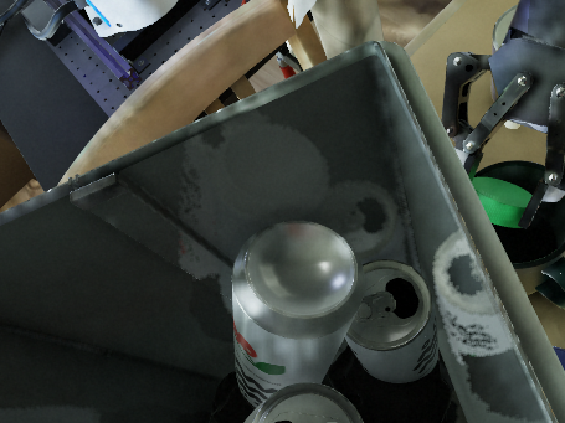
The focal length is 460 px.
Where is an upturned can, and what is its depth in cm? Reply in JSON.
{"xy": [282, 308], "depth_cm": 18.3}
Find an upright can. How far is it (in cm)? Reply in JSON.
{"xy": [400, 321], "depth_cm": 25.2}
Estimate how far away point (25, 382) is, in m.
0.23
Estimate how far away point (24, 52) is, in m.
0.81
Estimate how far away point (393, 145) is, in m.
0.18
